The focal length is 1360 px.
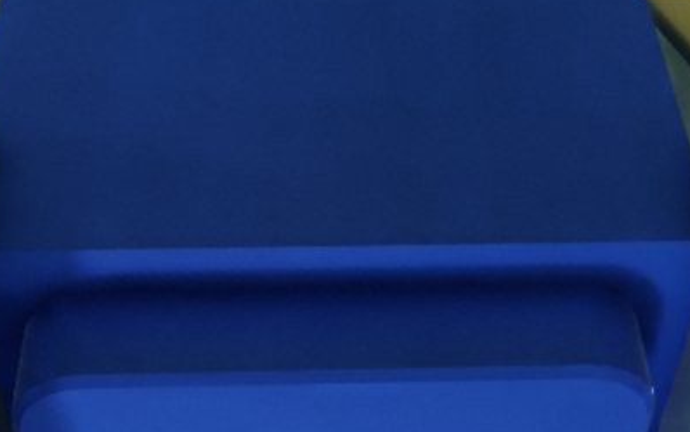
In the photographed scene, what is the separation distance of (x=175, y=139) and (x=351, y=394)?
0.014 metres

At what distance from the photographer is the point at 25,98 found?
0.061 metres

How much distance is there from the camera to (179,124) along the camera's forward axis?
0.198 ft

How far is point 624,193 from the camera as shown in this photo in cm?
5.8

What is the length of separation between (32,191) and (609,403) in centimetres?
2.6

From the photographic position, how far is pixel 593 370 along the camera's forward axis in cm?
5.5

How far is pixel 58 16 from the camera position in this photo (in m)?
0.065

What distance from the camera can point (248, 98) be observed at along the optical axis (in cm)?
6.2

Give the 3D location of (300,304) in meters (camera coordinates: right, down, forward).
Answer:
(-0.002, 0.004, 0.057)

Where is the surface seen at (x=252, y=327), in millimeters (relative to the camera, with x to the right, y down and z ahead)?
(-4, 5, 56)

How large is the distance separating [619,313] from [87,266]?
2.2 centimetres

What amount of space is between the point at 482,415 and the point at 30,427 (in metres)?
0.019

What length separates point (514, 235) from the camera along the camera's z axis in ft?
0.184

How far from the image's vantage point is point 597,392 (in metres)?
0.056

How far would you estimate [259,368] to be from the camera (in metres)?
0.054

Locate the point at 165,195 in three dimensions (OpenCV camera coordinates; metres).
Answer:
(-0.008, -0.001, 0.057)
